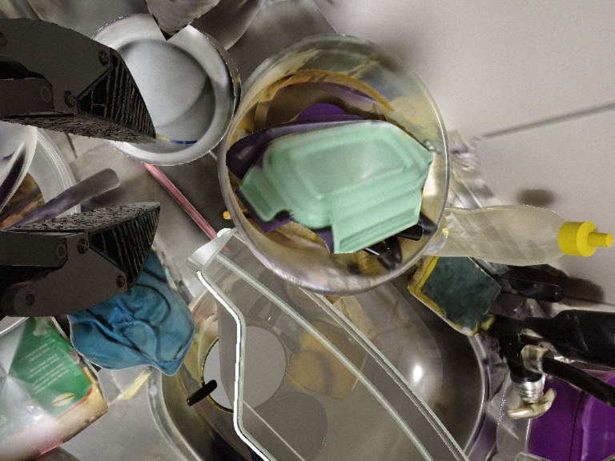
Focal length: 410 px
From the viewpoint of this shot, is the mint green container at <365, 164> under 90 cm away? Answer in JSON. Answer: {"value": true}
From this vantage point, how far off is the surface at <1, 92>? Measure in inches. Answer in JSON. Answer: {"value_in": 3.7}
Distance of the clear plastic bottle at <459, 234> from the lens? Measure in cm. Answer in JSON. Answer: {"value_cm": 41.2}
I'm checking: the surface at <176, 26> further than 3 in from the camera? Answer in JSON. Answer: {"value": true}
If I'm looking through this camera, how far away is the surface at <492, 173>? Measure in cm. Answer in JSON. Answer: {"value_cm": 46.7}
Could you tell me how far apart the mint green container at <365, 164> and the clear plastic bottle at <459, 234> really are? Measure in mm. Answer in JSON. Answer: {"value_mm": 125}
